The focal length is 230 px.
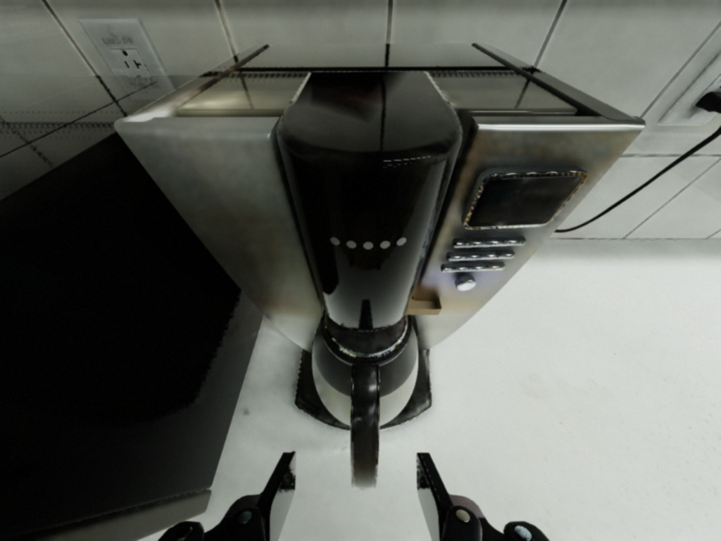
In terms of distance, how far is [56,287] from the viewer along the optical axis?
0.428 feet

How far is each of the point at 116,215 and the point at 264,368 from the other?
0.971 feet

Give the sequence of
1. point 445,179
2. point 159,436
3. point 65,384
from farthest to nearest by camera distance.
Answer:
1. point 159,436
2. point 65,384
3. point 445,179

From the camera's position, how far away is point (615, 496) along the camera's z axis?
0.281 meters

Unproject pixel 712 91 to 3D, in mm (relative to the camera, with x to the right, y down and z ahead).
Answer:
(498, -253, 321)

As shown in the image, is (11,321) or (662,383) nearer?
(11,321)

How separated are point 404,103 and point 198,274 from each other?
25.2cm

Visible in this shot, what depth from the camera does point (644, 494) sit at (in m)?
0.282

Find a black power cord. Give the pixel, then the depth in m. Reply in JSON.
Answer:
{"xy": [622, 200], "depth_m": 0.383}

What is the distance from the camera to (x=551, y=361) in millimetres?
381

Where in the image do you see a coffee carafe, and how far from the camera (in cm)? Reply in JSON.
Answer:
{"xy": [348, 380], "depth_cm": 20.9}

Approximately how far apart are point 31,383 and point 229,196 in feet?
0.486

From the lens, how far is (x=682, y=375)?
36.6cm

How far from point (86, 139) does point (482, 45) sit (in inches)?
12.38

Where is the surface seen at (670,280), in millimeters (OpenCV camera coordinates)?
(660, 20, 482)

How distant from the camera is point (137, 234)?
0.580 feet

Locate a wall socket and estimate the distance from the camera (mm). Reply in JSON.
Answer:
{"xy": [673, 114], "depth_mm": 344}

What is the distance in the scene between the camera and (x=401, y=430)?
0.324m

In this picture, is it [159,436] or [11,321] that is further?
[159,436]

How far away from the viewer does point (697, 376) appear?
1.199 feet
